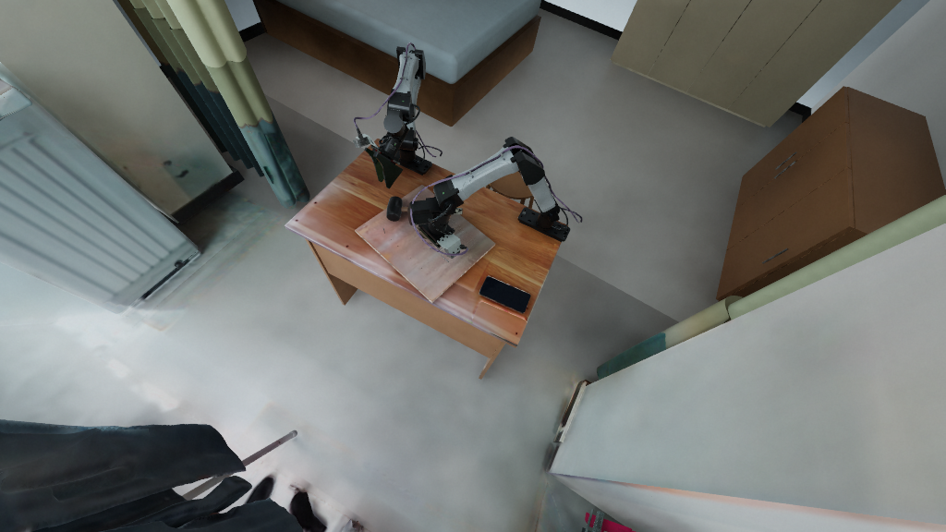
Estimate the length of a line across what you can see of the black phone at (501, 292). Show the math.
Actual span ~ 16.4 cm
Edges: (482, 284), (527, 304)
Apparent span = sqrt((527 - 482)**2 + (304 - 284)**2) = 49 px
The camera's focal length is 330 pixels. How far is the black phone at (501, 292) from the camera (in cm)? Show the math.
Depth = focal length * actual span / apparent span = 330 * 16.4 / 49 = 110.4 cm
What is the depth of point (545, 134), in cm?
269.5
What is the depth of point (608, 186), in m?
2.478
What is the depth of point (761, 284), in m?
1.784
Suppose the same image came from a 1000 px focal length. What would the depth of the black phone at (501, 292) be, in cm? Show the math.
Depth = focal length * actual span / apparent span = 1000 * 16.4 / 49 = 334.7 cm
